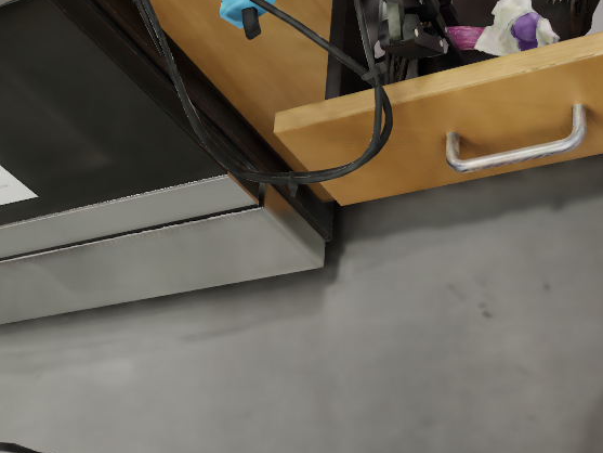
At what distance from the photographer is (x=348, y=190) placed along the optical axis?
1.050 meters

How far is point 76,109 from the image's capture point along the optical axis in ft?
5.149

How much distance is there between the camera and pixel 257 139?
1767 millimetres

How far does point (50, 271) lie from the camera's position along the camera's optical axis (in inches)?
77.08

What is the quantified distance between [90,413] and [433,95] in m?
1.229

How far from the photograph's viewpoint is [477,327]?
5.810ft

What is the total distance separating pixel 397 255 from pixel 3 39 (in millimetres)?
695

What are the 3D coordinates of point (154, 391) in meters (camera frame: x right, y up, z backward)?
(-0.225, -0.252, -1.979)

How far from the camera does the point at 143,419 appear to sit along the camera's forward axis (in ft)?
6.439

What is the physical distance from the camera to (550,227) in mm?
1794

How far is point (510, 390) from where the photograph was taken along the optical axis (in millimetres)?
1704

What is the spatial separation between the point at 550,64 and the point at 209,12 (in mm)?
699

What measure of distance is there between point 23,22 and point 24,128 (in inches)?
8.67

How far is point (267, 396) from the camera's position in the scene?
73.90 inches

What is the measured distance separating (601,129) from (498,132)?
7.2cm

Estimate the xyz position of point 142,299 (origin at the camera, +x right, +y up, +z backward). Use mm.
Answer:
(-256, -118, -2083)

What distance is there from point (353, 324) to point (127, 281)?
35.8 centimetres

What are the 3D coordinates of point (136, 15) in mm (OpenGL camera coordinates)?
(-197, 253, -1539)
